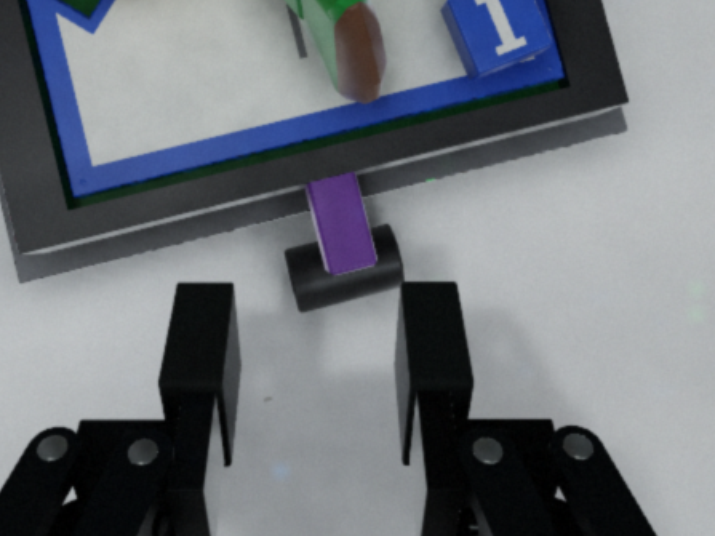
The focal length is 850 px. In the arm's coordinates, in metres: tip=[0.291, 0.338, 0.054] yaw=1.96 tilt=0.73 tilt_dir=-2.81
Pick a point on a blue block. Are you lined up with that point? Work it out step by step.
Blue block: pixel (507, 31)
Going straight down, the gripper lands at: (304, 294)
Error right in the picture ≈ 0.038 m
Error up in the picture ≈ 0.051 m
Picture right, in the arm's axes = (cos(yaw), sin(yaw)) = (cos(1.96), sin(1.96)) = (-0.379, 0.925)
Picture up, in the arm's axes = (-sin(yaw), cos(yaw)) = (-0.925, -0.379)
Move = error right × picture right + error up × picture up = 0.038 × (-0.379, 0.925) + 0.051 × (-0.925, -0.379) = (-0.062, 0.016) m
New position = tip + move = (0.291, 0.338) + (-0.062, 0.016) = (0.229, 0.354) m
Distance to move = √((-0.062)² + 0.016²) = 0.064 m
Lined up (within 0.02 m)? 0.064 ≥ 0.02, so no
